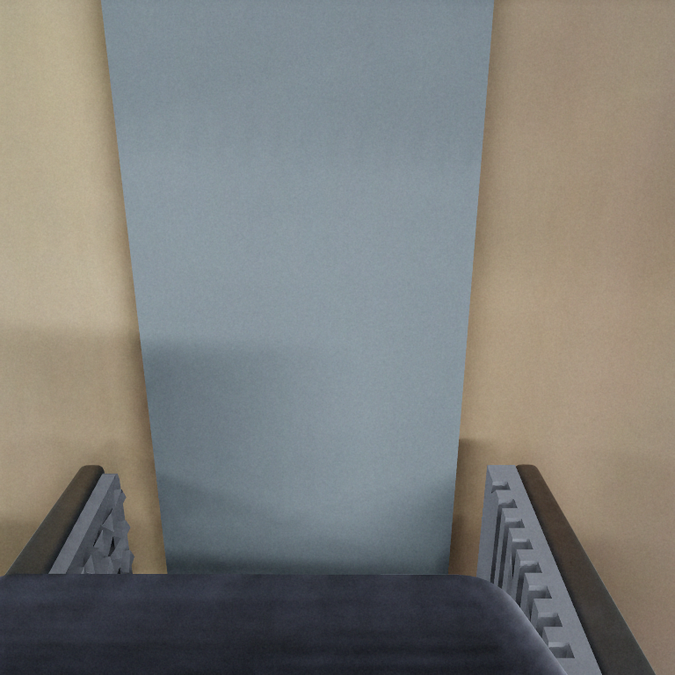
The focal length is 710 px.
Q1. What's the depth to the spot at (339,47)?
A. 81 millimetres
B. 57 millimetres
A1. A. 81 millimetres

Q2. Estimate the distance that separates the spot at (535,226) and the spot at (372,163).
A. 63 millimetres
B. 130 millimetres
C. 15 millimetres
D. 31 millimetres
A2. D. 31 millimetres

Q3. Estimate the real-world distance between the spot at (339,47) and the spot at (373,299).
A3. 31 millimetres

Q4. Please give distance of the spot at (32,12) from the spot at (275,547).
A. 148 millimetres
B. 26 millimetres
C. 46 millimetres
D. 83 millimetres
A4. D. 83 millimetres

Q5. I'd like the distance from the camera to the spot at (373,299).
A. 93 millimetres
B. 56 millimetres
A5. A. 93 millimetres

